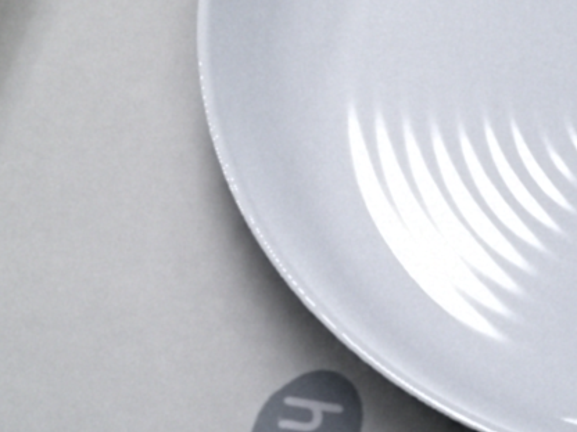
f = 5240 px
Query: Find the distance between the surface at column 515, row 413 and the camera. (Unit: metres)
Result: About 0.924 metres.
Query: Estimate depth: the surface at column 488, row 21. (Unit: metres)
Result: About 0.967 metres.
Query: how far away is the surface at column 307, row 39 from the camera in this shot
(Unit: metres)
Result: About 0.964 metres.
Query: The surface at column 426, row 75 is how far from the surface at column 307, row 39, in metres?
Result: About 0.023 metres.
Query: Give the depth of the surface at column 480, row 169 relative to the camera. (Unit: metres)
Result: About 0.951 metres.
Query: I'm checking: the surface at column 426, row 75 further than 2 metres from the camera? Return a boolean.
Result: False
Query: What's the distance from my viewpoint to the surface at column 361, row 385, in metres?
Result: About 0.936 metres.
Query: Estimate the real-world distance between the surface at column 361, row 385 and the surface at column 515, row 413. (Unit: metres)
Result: About 0.030 metres.
